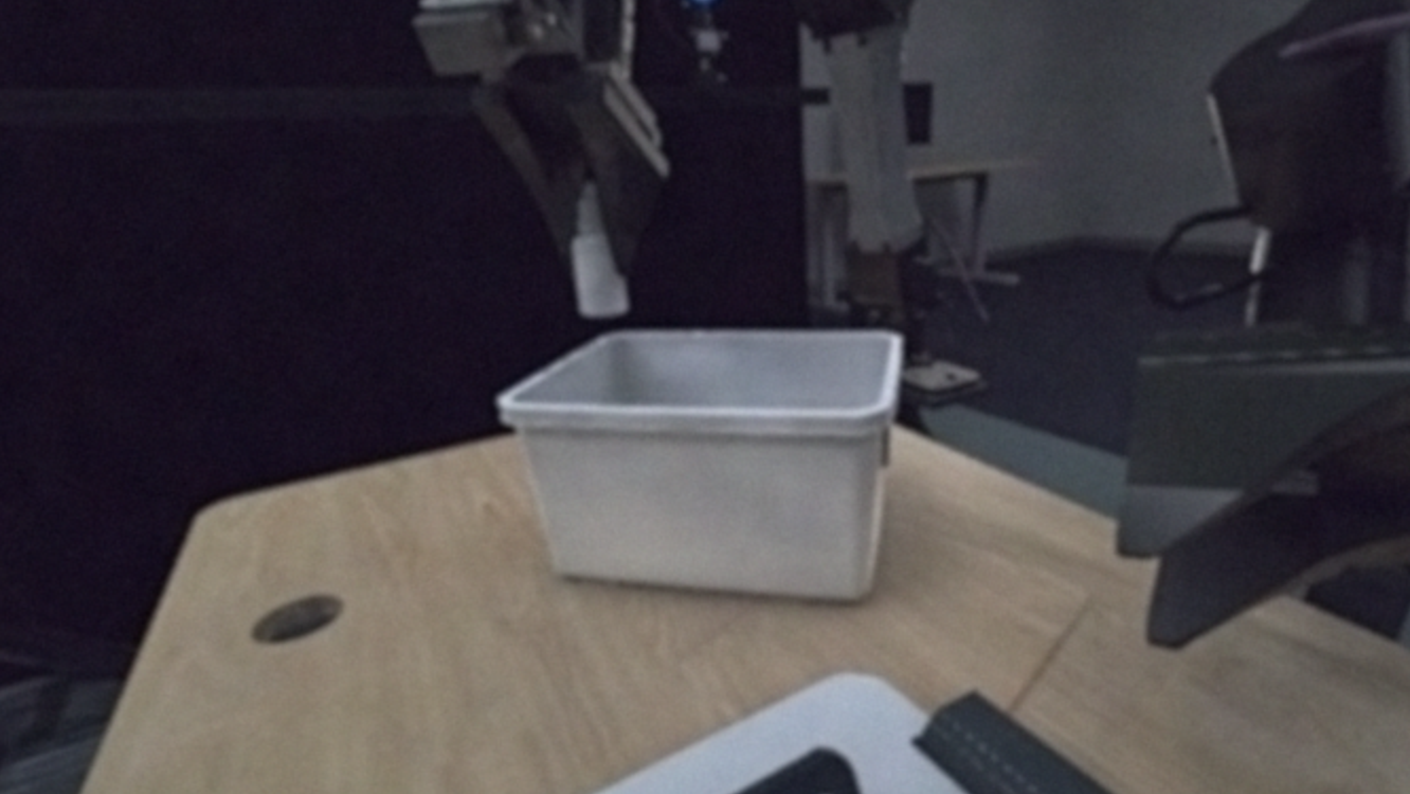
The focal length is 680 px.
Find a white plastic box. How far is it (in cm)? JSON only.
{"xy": [782, 435], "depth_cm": 36.8}
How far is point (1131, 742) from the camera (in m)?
0.307
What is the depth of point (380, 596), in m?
0.453
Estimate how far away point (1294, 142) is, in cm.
24.6
